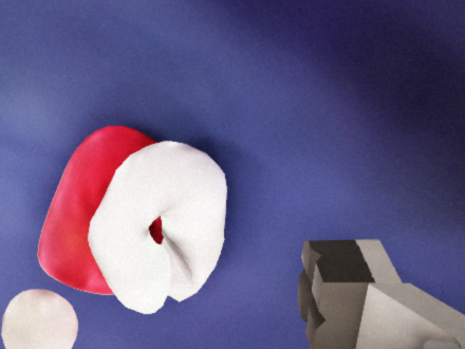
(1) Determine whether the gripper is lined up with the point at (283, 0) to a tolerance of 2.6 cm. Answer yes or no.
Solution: No
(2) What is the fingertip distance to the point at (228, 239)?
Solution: Something like 3.9 cm.
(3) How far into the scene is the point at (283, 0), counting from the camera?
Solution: About 14.6 cm from the camera.
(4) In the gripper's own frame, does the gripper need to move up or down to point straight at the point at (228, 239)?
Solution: The gripper should go down.
